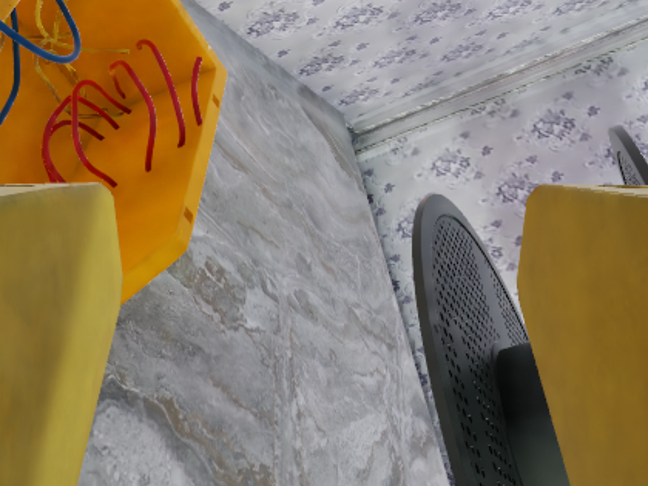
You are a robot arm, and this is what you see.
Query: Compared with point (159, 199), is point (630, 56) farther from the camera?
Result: Yes.
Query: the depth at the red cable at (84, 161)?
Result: Somewhere near 32.5 centimetres.
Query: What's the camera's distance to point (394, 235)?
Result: 95.0 centimetres from the camera.
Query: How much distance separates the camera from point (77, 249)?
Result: That's 7.0 centimetres.
